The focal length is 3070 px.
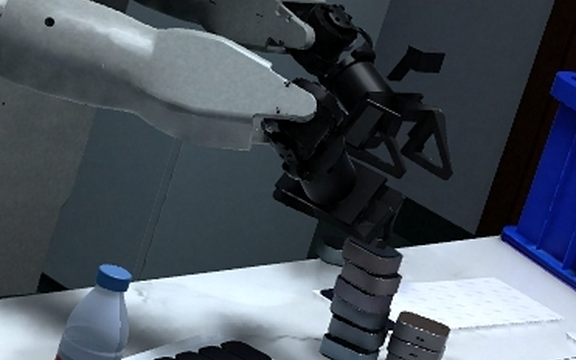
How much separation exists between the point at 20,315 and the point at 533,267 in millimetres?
926

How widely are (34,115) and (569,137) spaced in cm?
73.5

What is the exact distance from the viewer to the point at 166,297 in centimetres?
335.0

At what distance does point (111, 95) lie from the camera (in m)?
3.09

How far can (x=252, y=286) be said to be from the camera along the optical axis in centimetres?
347.3

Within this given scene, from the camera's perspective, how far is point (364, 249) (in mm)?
3279

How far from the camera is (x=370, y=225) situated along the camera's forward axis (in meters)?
3.18

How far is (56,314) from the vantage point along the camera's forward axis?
10.484ft

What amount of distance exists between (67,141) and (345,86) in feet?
1.11

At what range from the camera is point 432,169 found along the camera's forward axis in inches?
139.10

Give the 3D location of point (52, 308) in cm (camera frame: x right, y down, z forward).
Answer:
(-24.7, 13.4, 320.9)

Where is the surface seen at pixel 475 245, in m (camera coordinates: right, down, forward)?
(0.238, 0.084, 3.890)

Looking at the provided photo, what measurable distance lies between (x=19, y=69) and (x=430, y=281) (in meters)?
0.78

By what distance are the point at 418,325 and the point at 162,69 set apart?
459mm

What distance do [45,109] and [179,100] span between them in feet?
1.68

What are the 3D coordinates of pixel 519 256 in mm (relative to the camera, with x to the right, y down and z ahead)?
(294, 98, 3903)

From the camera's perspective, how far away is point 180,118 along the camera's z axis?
307.7 cm

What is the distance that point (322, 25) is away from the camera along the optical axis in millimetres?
3540
